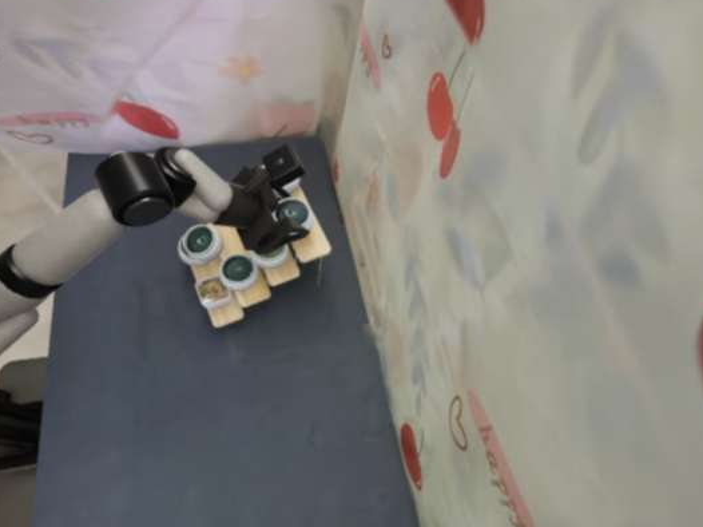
The square white pot at <214, 292> is further than the spot at <225, 199> by how much? Answer: around 0.223 metres
For this image, is the spot at <233, 244> less than 1.6 metres away from the camera? Yes or no? Answer: yes
is the round white pot at <234, 269> closer than 0.3 metres to the camera
Yes or no? Answer: no
